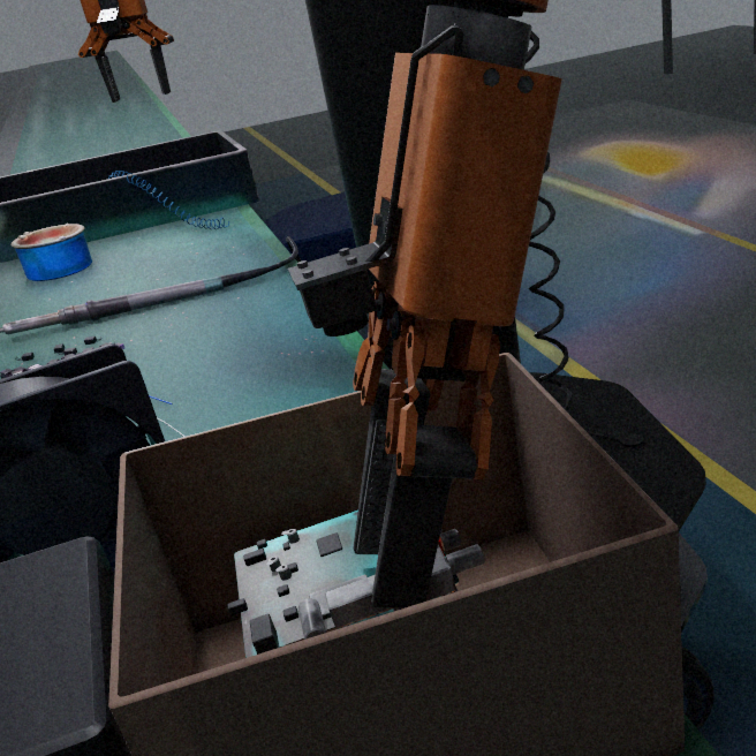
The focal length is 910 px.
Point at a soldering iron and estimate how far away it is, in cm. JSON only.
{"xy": [116, 308], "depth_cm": 96.7}
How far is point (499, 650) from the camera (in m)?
0.324
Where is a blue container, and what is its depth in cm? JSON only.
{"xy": [59, 248], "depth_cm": 112.1}
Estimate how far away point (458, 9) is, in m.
0.294
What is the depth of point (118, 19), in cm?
131.1
